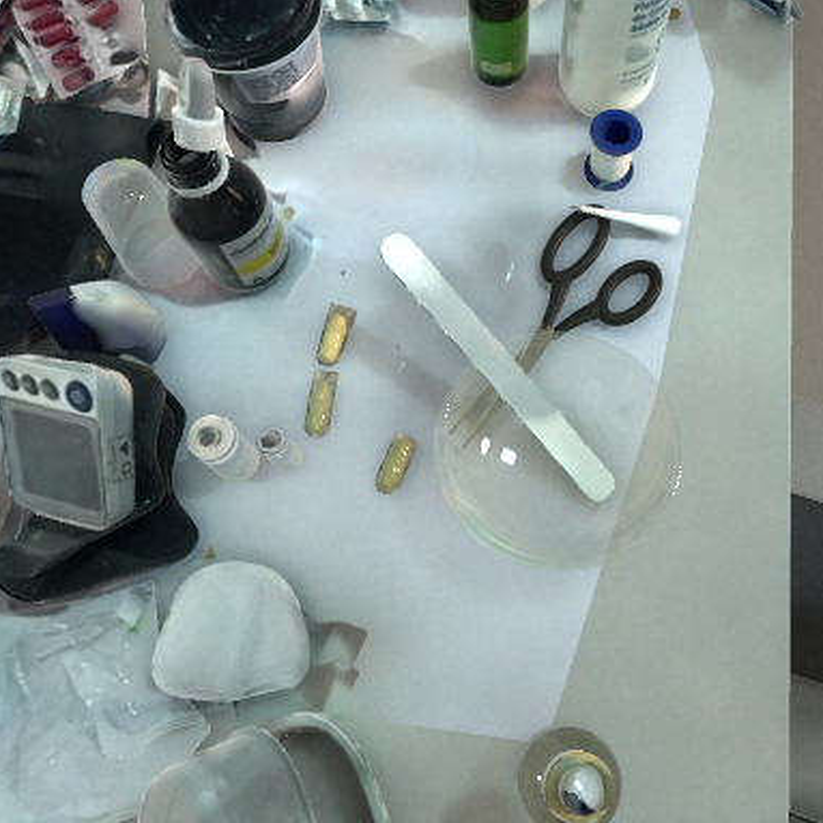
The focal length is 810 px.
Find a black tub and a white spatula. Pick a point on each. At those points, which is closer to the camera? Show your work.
Black tub: at (282, 114), depth ≈ 47.8 cm
White spatula: at (566, 452), depth ≈ 40.9 cm
Comparison: 40.9 < 47.8
Answer: white spatula
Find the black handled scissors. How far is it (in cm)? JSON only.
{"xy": [587, 314], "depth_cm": 45.0}
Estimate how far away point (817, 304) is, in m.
1.275
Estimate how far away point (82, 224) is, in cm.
46.1
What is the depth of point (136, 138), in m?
0.488
